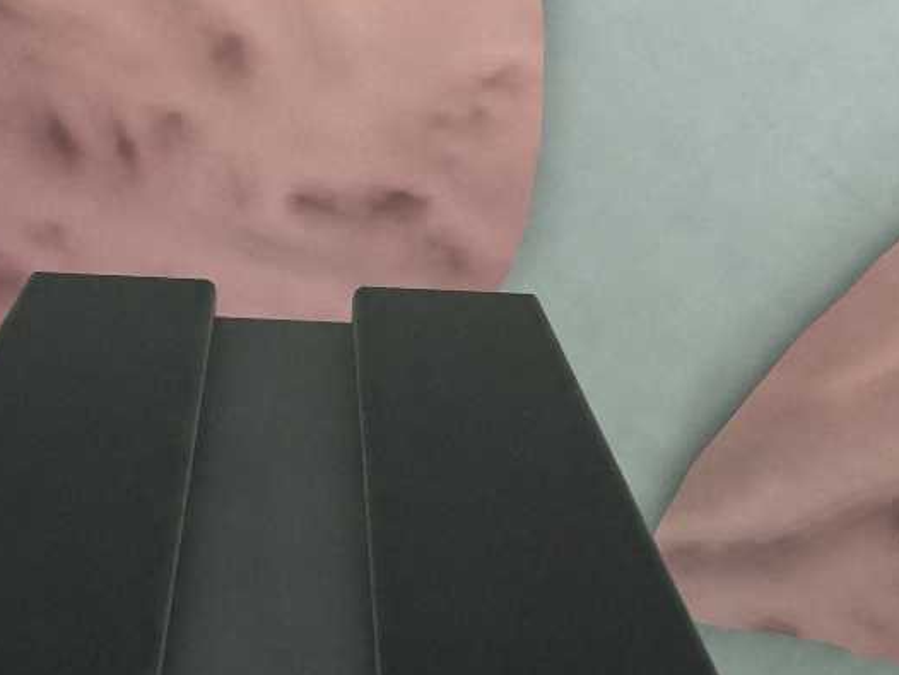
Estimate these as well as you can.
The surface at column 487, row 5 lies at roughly 0.281m from the camera.
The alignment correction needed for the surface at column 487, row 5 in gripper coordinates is 0.030m right and 0.014m down.
